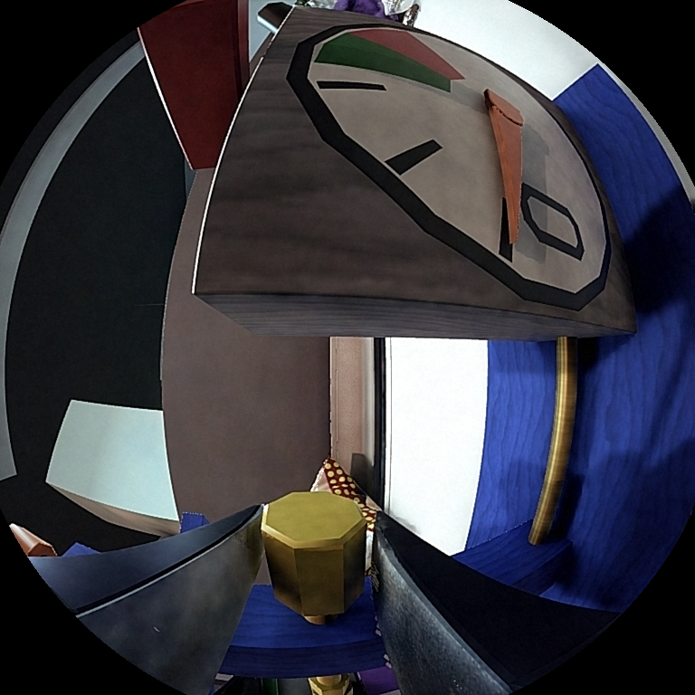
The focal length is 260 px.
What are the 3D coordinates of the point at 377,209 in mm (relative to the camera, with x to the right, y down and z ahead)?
(4, -16, 28)

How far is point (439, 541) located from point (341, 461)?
23.2cm

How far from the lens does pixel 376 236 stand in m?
0.028

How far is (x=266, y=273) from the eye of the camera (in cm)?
2.5

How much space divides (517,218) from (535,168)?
0.081 ft

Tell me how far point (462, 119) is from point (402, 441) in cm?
27.2

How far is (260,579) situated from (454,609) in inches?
22.83

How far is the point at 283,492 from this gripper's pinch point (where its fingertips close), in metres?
0.404

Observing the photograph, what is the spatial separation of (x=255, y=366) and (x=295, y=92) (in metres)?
0.410

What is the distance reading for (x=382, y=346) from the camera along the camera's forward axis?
24.85 inches

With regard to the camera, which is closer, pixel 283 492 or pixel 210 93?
pixel 210 93

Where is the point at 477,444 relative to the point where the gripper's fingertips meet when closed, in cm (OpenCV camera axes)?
(9.0, 1.3, 8.8)

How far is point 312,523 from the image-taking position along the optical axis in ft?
0.147

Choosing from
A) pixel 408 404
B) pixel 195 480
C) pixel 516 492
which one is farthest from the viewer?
pixel 195 480

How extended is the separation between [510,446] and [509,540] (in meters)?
0.045

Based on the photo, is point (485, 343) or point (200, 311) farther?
point (200, 311)

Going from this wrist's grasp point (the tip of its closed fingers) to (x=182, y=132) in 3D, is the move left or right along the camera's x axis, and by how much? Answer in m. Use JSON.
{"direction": "left", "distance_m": 0.035}

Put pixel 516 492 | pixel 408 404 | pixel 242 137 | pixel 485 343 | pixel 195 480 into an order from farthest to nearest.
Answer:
pixel 195 480 > pixel 408 404 > pixel 485 343 > pixel 516 492 > pixel 242 137

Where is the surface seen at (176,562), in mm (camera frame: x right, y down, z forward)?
(-25, 32, 24)

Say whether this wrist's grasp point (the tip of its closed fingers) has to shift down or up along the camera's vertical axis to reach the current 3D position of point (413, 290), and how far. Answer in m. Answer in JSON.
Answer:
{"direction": "up", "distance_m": 0.055}

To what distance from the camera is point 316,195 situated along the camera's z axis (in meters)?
0.026

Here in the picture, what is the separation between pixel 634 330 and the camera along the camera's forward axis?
0.148ft

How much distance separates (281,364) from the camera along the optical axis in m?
0.415

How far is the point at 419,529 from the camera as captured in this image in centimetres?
20.5

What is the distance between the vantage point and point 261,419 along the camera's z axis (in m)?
0.399

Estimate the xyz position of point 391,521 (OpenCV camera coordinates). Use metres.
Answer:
(0.010, 0.039, 0.050)
